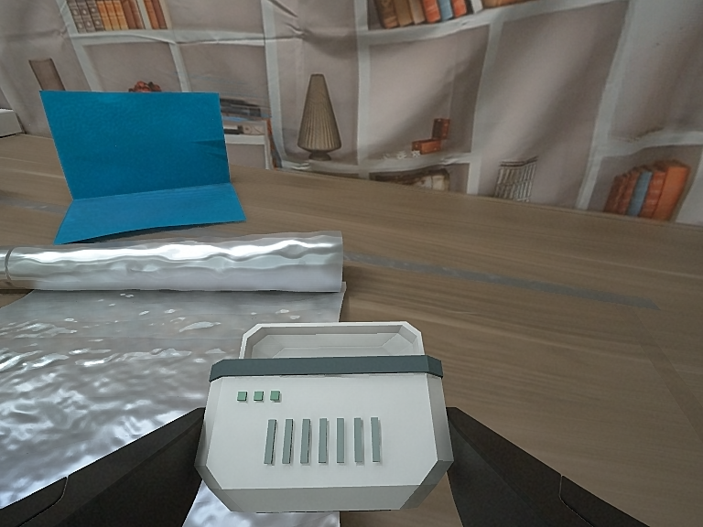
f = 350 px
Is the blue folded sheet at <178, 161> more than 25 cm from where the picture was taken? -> yes
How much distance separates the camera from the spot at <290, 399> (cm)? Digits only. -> 9
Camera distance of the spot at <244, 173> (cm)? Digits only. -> 63
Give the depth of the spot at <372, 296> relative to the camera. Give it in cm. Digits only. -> 36
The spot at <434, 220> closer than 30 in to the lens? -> yes
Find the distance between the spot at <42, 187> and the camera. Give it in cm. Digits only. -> 53
